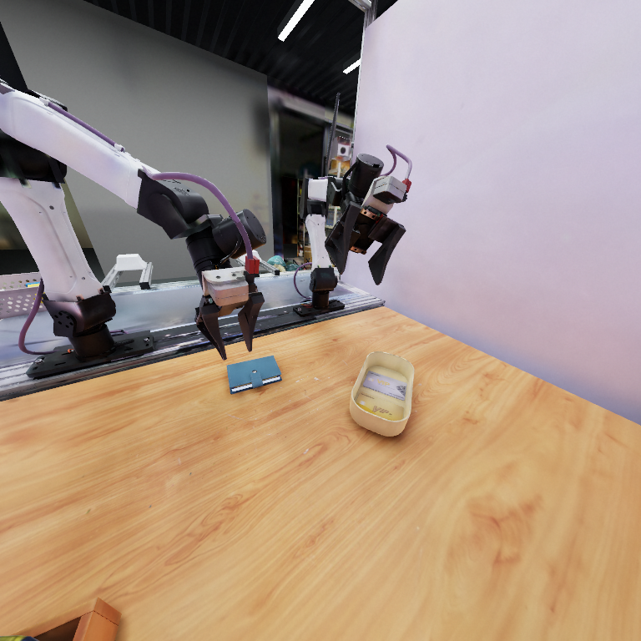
Is it the beige oval tray at pixel (368, 420) or the grey card at pixel (376, 378) that's farther from the camera? Answer in a sentence.
=> Of the beige oval tray at pixel (368, 420) and the grey card at pixel (376, 378), the one sitting further away is the grey card.
Is it the spot at (118, 146) or the spot at (442, 529) that's farther from the camera? Answer in a sentence.
=> Of the spot at (118, 146) and the spot at (442, 529), the one sitting further away is the spot at (118, 146).
Is it the card holder at pixel (267, 365) or the spot at (97, 536) that's farther from the camera? Answer in a sentence.
=> Of the card holder at pixel (267, 365) and the spot at (97, 536), the one sitting further away is the card holder at pixel (267, 365).
Is it the spot at (330, 587) or the spot at (340, 336) that's farther from the camera? Answer in a sentence.
=> Of the spot at (330, 587) and the spot at (340, 336), the one sitting further away is the spot at (340, 336).
Is it the spot at (39, 313) or the spot at (209, 396) that's farther from the camera? Answer in a sentence.
=> Of the spot at (39, 313) and the spot at (209, 396), the one sitting further away is the spot at (39, 313).
Between the beige oval tray at pixel (368, 420) and the card holder at pixel (267, 365), what's the distance? Roughly is fine. Answer in a sentence.
=> The segment joining the beige oval tray at pixel (368, 420) and the card holder at pixel (267, 365) has a length of 24cm.
